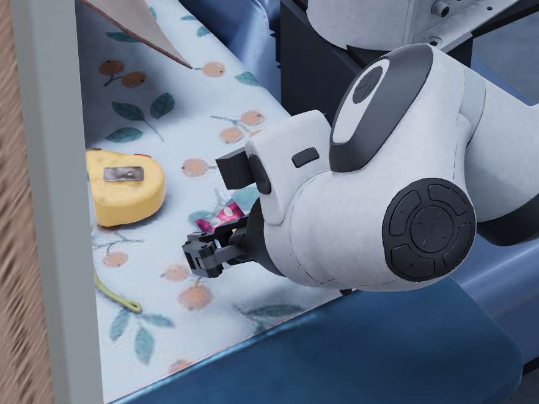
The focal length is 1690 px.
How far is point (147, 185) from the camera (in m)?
1.470
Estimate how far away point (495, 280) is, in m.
2.040
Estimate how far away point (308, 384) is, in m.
1.357
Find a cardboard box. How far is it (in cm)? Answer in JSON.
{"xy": [148, 33], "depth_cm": 152.7}
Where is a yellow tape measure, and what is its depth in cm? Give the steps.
Pixel: (137, 175)
Opposite edges: (91, 188), (164, 176)
Span in the image = sqrt((164 - 91)^2 + (188 - 176)^2) = 74 px
True span ≈ 6.6 cm
Depth = focal length * true span / span in the image = 1690 * 6.6 / 74 = 150.7 cm
